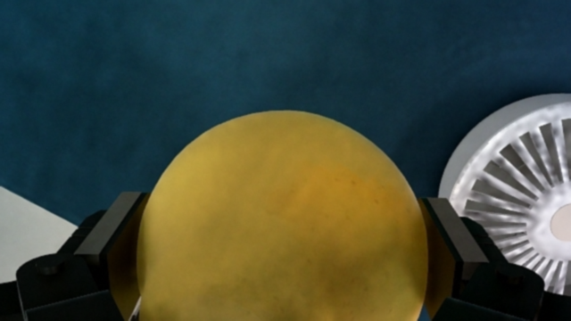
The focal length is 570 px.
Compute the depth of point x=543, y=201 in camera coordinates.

Roughly 21.7 cm.

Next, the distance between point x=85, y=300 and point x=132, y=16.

Roughly 16.0 cm.

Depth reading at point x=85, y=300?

Roughly 8.5 cm.

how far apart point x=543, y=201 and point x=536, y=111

Roughly 3.5 cm.

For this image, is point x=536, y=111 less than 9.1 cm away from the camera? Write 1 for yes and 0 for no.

0

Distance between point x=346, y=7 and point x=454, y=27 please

Roughly 4.4 cm.

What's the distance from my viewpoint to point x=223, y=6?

Roughly 22.2 cm.

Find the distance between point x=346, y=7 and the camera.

Roughly 22.2 cm.

